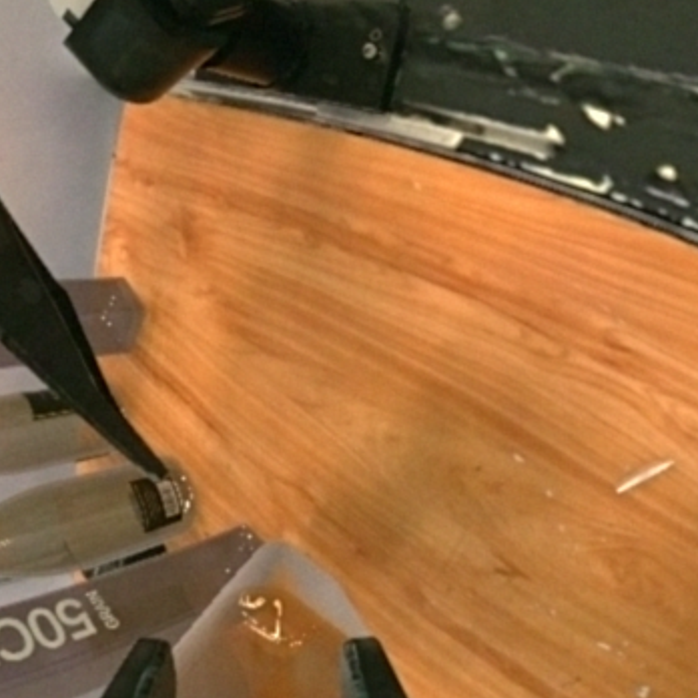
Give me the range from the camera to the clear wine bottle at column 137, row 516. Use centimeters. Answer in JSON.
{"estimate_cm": 44.2}
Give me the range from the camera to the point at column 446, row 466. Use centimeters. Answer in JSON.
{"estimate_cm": 32.9}
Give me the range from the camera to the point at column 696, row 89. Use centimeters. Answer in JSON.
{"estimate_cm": 21.1}
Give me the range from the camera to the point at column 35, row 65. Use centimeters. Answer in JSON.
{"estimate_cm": 47.0}
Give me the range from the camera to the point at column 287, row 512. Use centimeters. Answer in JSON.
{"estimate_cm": 42.0}
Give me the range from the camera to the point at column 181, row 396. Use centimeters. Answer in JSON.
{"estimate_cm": 49.2}
